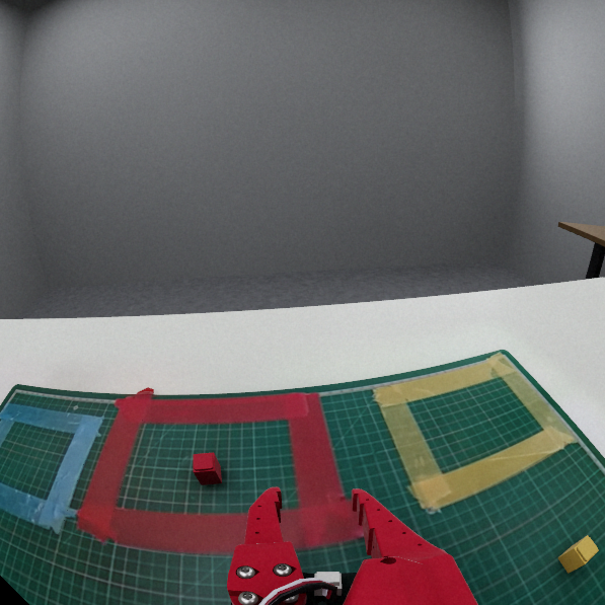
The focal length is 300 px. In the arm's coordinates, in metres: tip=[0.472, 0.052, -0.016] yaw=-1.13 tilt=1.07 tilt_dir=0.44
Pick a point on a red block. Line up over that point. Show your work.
Red block: pixel (209, 475)
Spot straight below the gripper: (320, 524)
Offset right in the picture: about -0.076 m
Offset up in the picture: about 0.024 m
Picture right, in the arm's axes = (cos(yaw), sin(yaw)) = (cos(-1.13), sin(-1.13)) = (0.427, -0.904)
Picture up, in the arm's axes = (-sin(yaw), cos(yaw)) = (0.904, 0.427)
Move = offset right * picture right + offset up * picture up = -0.076 * (0.427, -0.904) + 0.024 * (0.904, 0.427) = (-0.011, 0.079) m
Goal = tip + move = (0.472, 0.052) + (-0.011, 0.079) = (0.461, 0.131) m
Distance to move = sqrt((-0.011)^2 + 0.079^2) = 0.080 m
Lined up already (within 0.02 m)? 0.080 >= 0.02, so no
